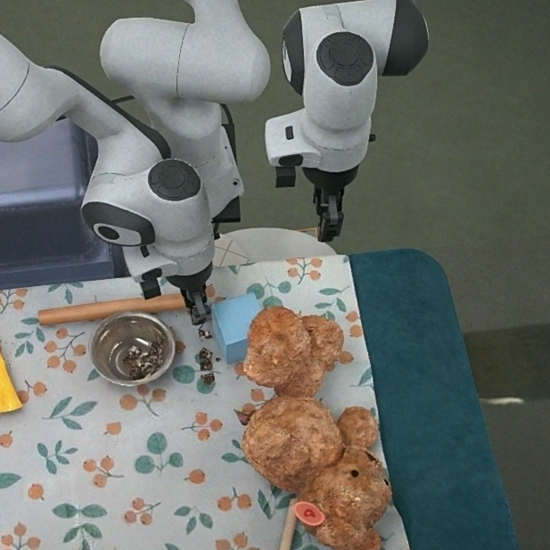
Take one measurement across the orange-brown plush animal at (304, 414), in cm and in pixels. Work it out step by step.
Actual size ≈ 35.4 cm
Edge pixels: (281, 305), (333, 549)
Size in pixels = sqrt((333 - 281)^2 + (549 - 305)^2) = 249 px
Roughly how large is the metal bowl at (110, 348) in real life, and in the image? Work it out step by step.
Actual size ≈ 13.5 cm
Edge pixels: (88, 348), (175, 348)
Size in pixels = 175 - 88 = 87 px
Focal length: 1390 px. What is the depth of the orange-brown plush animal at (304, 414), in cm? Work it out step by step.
Distance = focal length * actual size / size in pixels = 1390 * 35.4 / 249 = 197.6 cm
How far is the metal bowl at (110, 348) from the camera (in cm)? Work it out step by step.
Distance = focal length * actual size / size in pixels = 1390 * 13.5 / 87 = 215.7 cm
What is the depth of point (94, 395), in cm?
217.1
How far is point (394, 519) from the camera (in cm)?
205.1
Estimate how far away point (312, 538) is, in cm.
203.7
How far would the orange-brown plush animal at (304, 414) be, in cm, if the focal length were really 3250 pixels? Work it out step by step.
Distance = focal length * actual size / size in pixels = 3250 * 35.4 / 249 = 462.0 cm
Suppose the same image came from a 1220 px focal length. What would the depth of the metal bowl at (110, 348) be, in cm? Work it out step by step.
Distance = focal length * actual size / size in pixels = 1220 * 13.5 / 87 = 189.3 cm
